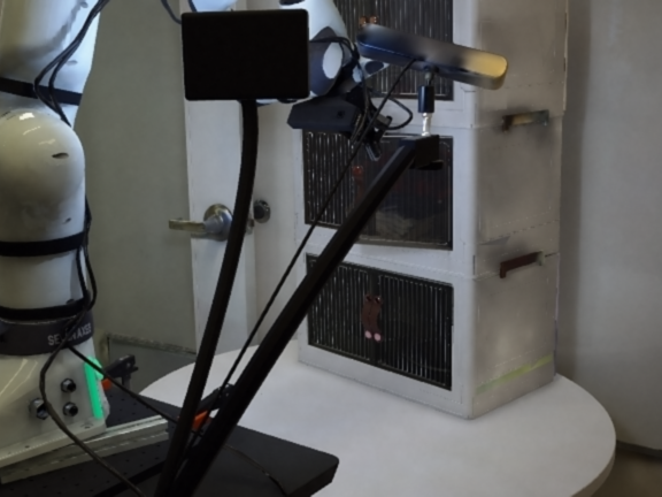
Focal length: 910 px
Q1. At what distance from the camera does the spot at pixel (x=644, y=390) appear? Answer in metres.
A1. 1.90 metres.

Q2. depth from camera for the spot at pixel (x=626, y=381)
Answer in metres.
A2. 1.92 metres.

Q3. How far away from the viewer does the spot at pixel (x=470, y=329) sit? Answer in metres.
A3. 1.65 metres.

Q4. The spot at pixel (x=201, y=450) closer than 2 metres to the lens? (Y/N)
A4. Y.

